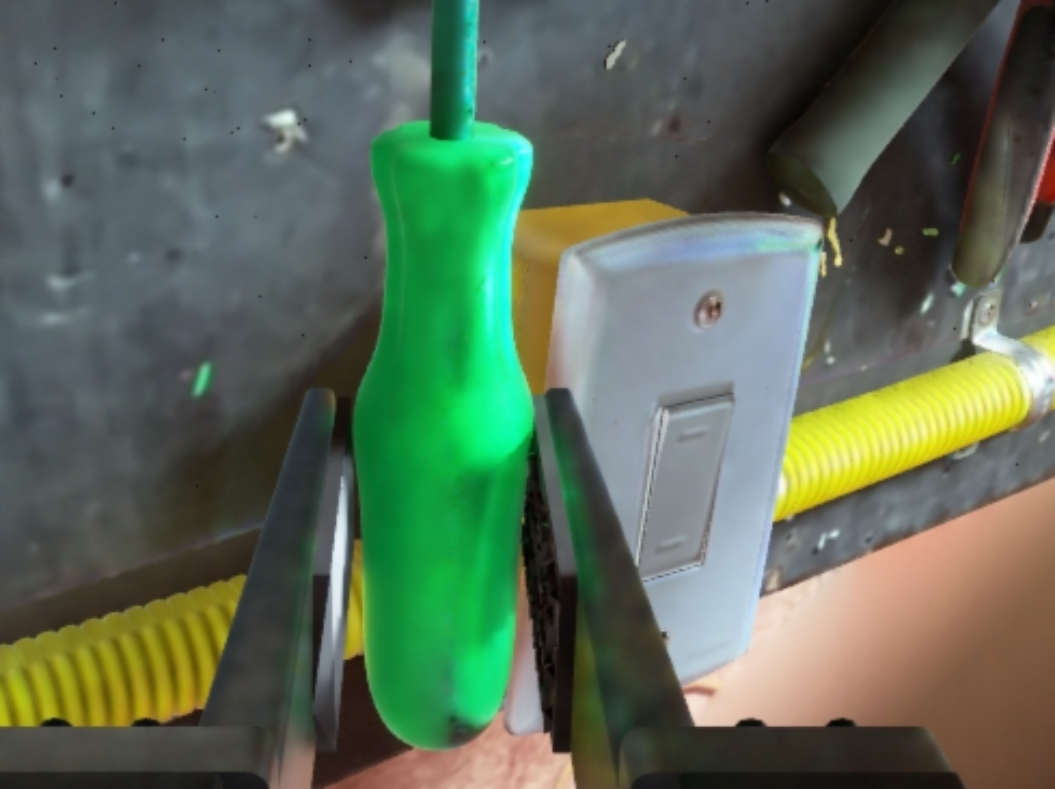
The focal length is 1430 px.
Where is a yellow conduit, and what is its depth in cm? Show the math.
Pixel: (857, 449)
Edge pixels: (875, 390), (906, 469)
Apparent size = sqrt((906 - 875)^2 + (469 - 390)^2) = 85 px
True size ≈ 2.4 cm
Distance = focal length * true size / apparent size = 1430 * 2.4 / 85 = 40.4 cm
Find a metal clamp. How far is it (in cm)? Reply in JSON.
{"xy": [980, 326], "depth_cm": 45.6}
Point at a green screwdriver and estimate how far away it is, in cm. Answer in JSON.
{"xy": [445, 535], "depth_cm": 19.3}
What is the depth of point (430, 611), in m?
0.198
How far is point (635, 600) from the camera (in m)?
0.152
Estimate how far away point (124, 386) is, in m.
0.287
